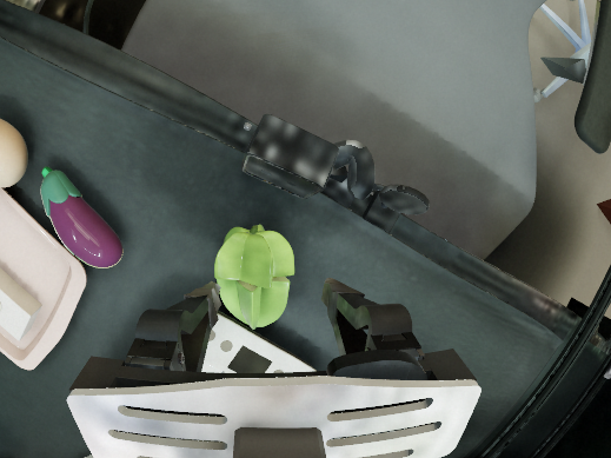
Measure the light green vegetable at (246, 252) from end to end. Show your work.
Actual size ~ 4.8 cm
Edges: (220, 248), (294, 262)
Size in the image = sqrt((294 - 220)**2 + (262 - 248)**2) = 75 px
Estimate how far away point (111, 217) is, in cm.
24.0
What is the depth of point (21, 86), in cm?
21.6
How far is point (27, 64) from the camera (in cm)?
21.3
